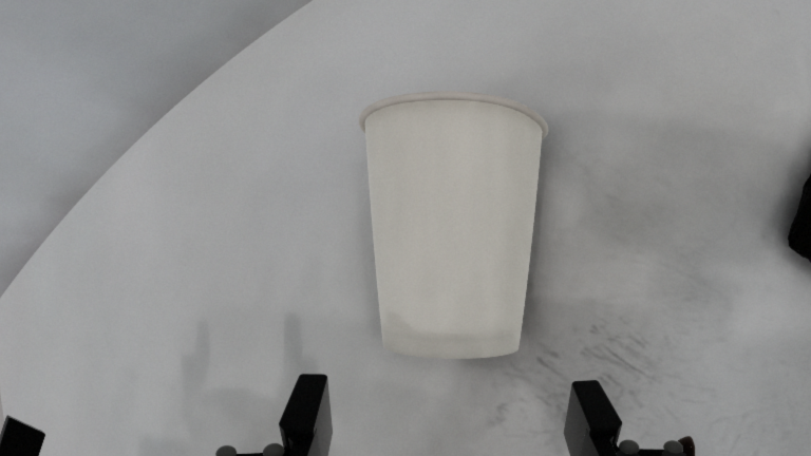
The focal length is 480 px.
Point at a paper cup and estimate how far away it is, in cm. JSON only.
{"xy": [445, 262], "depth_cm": 14.9}
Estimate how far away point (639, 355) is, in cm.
17.5
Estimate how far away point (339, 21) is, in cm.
25.0
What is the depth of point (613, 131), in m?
0.19
